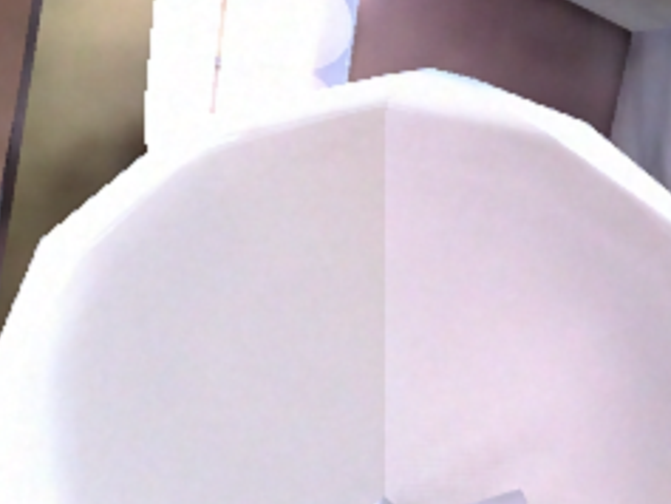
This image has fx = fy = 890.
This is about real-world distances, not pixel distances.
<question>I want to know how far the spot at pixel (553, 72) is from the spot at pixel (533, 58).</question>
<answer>It comes to 1.4 cm.</answer>
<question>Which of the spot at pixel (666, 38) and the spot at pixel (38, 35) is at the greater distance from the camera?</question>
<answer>The spot at pixel (666, 38) is deeper.</answer>
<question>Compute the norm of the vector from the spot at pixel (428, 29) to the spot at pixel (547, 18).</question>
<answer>My estimate is 6.6 cm.</answer>
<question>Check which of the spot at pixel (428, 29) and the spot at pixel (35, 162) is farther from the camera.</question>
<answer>It would be the spot at pixel (428, 29).</answer>
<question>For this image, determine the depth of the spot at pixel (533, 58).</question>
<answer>Its depth is about 49.0 cm.</answer>
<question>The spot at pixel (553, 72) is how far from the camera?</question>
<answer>The spot at pixel (553, 72) sits about 49.0 cm away.</answer>
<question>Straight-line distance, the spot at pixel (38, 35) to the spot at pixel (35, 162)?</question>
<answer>They're about 4.6 cm apart.</answer>
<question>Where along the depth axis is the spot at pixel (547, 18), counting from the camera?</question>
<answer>Roughly 48.5 cm from the viewpoint.</answer>
